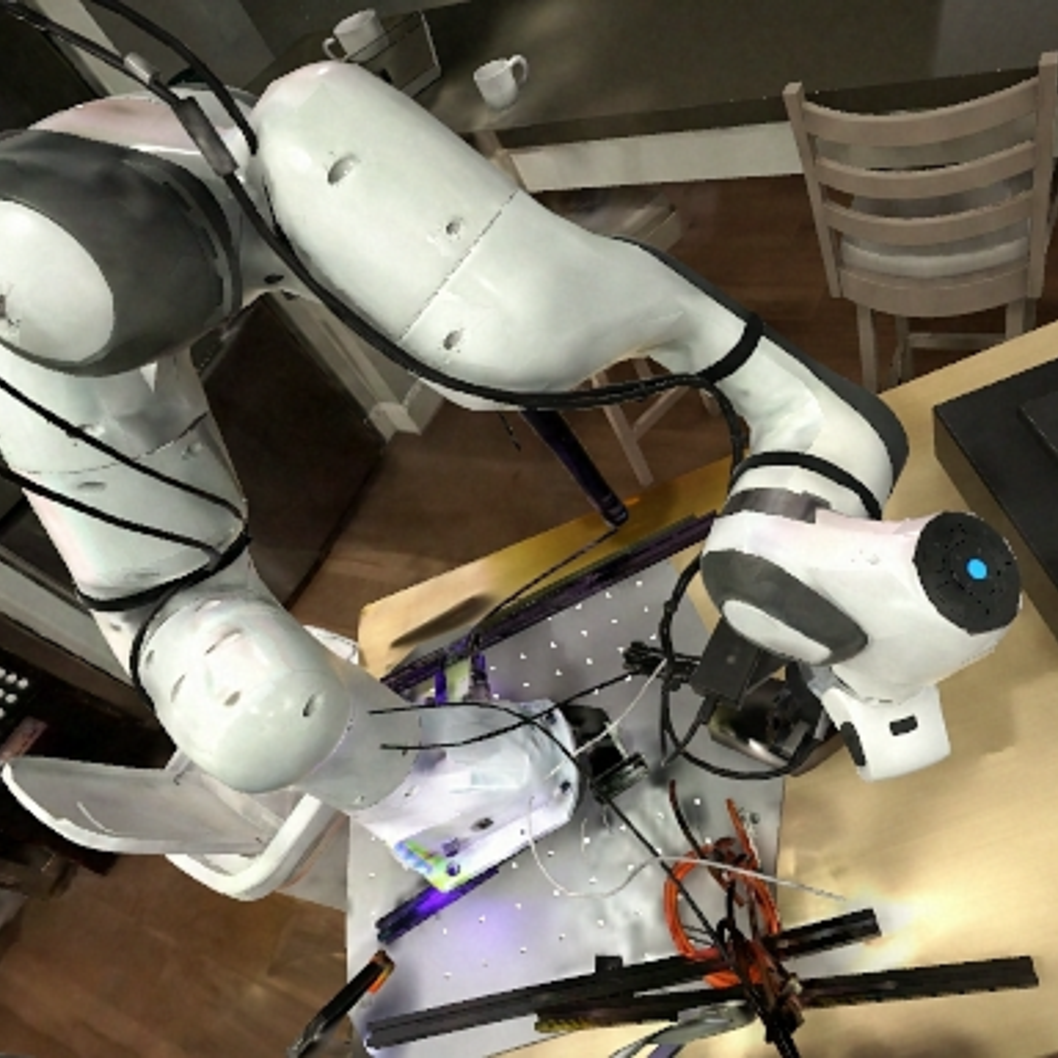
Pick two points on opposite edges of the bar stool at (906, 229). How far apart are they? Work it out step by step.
Real size ≈ 40.6 cm
Opposite edges: (818, 240), (1057, 211)
Size in pixels = √((1057 - 818)² + (240 - 211)²) = 241 px
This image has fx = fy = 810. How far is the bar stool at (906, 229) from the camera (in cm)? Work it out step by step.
Depth = focal length · real size / size in pixels = 810 · 40.6 / 241 = 136.5 cm
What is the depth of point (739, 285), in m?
2.514
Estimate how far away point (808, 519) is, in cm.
47.5
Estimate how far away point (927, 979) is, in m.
0.651
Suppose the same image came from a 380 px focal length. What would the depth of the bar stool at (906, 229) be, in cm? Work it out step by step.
Depth = focal length · real size / size in pixels = 380 · 40.6 / 241 = 64.0 cm
